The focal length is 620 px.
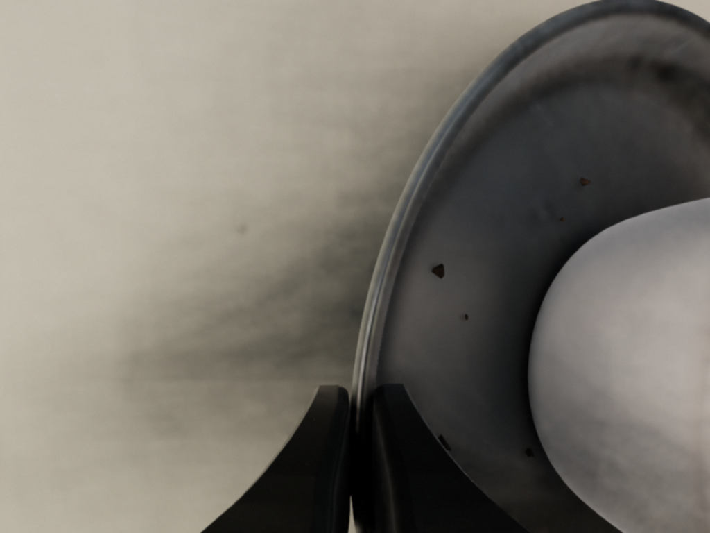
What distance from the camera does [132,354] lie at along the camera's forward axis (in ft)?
0.540

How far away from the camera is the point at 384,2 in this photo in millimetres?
198

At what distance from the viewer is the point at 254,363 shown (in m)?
0.183

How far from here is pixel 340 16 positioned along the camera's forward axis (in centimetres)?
19.0

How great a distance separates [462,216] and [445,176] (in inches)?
0.42

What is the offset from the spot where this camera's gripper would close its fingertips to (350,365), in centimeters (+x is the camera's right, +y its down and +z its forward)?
(-0.3, -0.1, 7.3)

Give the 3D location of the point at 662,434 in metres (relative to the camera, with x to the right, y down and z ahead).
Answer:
(0.058, 0.031, 0.116)

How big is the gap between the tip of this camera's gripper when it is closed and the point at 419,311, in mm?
30

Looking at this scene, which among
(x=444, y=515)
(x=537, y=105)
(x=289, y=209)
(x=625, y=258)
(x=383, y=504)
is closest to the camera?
(x=444, y=515)

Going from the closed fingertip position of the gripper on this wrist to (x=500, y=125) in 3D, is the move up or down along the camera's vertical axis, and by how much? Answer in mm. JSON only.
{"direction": "up", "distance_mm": 67}

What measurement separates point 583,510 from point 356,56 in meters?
0.151

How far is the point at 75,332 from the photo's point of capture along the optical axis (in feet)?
0.515

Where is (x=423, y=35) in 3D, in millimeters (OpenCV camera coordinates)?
(23, -77, 207)

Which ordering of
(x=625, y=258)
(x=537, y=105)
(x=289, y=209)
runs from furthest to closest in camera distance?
(x=289, y=209)
(x=537, y=105)
(x=625, y=258)

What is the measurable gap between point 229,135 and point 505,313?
90 millimetres

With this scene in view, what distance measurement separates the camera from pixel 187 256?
171mm

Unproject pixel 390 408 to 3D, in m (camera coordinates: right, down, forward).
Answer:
(0.006, 0.025, 0.109)

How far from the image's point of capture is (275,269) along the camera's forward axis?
0.184m

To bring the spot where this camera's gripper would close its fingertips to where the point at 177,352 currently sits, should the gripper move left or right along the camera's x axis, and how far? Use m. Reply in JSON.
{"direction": "left", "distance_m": 0.050}

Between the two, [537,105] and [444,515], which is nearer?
[444,515]

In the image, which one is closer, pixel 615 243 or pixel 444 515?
pixel 444 515

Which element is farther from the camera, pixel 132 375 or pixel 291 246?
pixel 291 246

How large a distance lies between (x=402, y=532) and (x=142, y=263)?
0.114m

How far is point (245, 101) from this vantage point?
0.579 feet

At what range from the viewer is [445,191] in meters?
0.144

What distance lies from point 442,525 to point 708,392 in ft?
0.200

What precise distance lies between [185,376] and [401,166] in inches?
3.76
